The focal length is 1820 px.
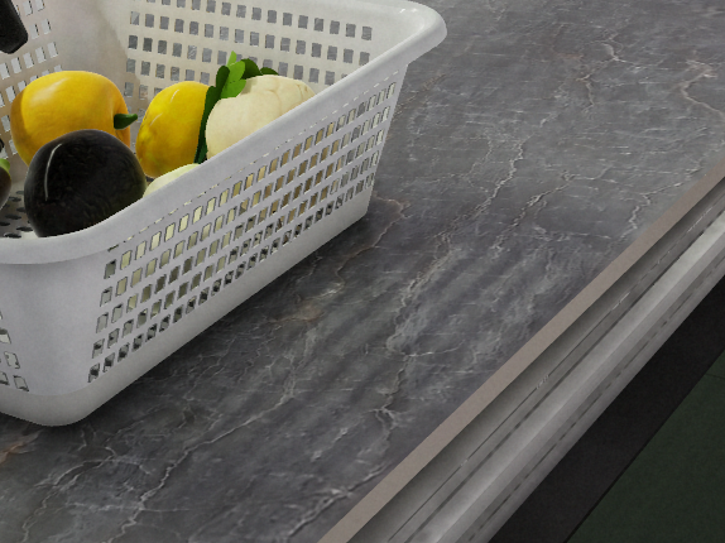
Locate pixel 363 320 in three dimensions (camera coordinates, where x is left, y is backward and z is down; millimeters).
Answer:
(0, -882, 24)

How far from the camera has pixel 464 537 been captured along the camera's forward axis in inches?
30.61

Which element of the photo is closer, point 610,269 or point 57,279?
point 57,279

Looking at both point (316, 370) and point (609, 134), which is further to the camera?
point (609, 134)

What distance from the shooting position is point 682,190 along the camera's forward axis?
1014mm

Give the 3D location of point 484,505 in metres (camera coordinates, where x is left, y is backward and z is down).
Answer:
(-0.052, -0.774, 0.100)

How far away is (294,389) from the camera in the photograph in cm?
82.2

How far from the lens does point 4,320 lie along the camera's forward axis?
758 millimetres

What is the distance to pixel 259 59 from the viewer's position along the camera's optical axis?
102.3cm

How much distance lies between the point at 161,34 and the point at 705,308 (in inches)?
13.95

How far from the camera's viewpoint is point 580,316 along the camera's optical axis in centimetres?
91.3

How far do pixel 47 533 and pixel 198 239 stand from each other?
16.2 centimetres

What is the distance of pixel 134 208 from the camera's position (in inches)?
29.01

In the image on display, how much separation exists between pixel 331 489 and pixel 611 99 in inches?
18.93

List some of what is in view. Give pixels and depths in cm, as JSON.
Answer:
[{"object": "white plastic basket", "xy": [49, 318], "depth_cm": 75.1}]

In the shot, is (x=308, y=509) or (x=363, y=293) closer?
(x=308, y=509)

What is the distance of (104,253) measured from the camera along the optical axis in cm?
74.9

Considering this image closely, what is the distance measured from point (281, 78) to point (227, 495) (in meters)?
0.292
